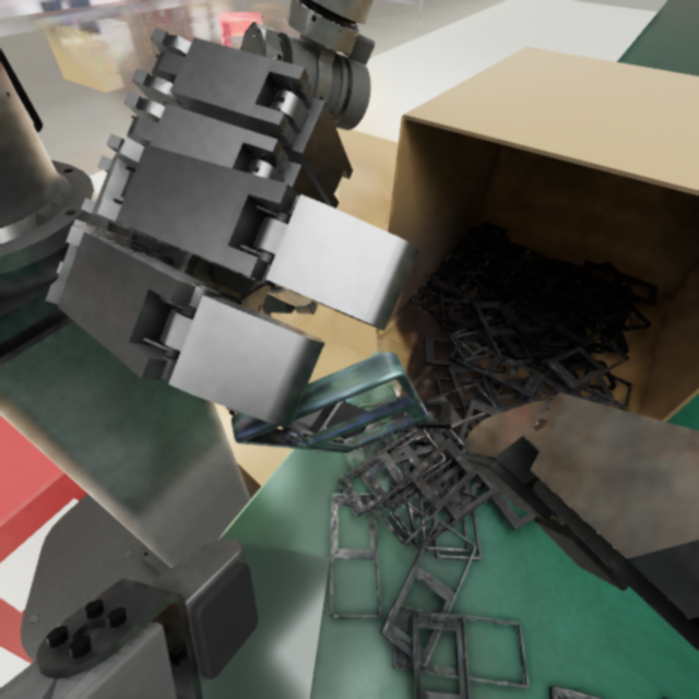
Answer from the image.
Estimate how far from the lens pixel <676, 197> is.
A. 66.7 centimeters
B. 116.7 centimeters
A.
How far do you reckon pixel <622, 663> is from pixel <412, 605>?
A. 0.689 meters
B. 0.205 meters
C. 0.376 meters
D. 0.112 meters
B.
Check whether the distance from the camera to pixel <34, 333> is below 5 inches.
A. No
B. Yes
A.
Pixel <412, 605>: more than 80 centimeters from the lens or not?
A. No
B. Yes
A.
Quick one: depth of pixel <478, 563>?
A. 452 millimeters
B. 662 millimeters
A.
